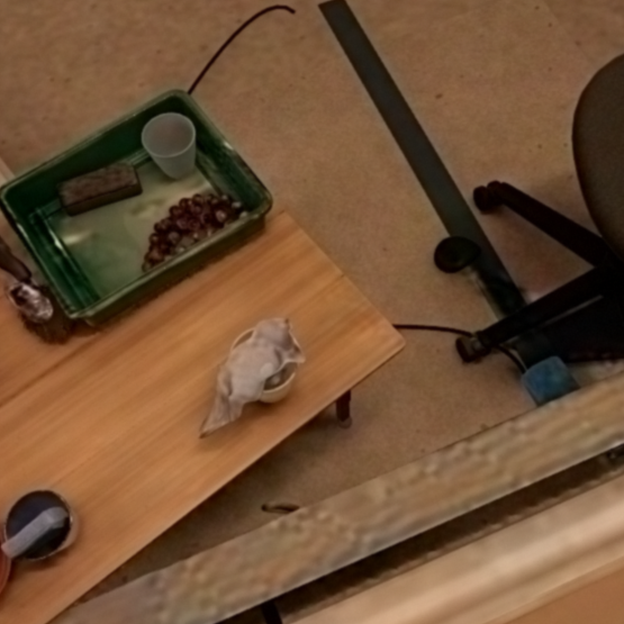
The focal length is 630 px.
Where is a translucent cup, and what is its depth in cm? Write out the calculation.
Pixel: (169, 138)
Endpoints: (168, 113), (168, 175)
Size in the image = 175 - 113 = 62 px
True size ≈ 9.4 cm
Depth = focal length × true size / size in the image = 630 × 9.4 / 62 = 95.5 cm
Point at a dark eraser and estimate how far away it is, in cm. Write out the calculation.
Pixel: (78, 189)
Endpoints: (59, 202), (138, 176)
Size in the image = √((138 - 59)² + (202 - 176)²) = 83 px
True size ≈ 13.0 cm
Depth = focal length × true size / size in the image = 630 × 13.0 / 83 = 98.7 cm
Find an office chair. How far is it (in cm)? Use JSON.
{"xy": [614, 156], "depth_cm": 94.2}
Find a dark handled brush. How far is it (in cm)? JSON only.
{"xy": [50, 319], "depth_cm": 92.7}
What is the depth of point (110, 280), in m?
0.973
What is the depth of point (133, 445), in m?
0.886
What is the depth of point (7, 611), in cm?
81.7
